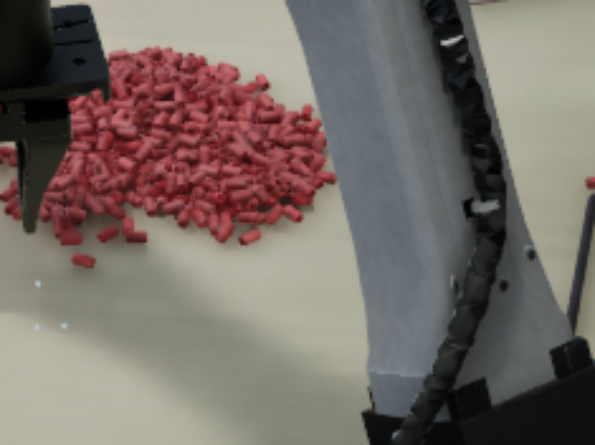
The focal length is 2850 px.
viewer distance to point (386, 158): 0.97 m
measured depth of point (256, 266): 1.36 m
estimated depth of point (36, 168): 1.28 m
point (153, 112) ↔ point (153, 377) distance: 0.21 m
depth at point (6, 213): 1.39 m
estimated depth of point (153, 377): 1.28 m
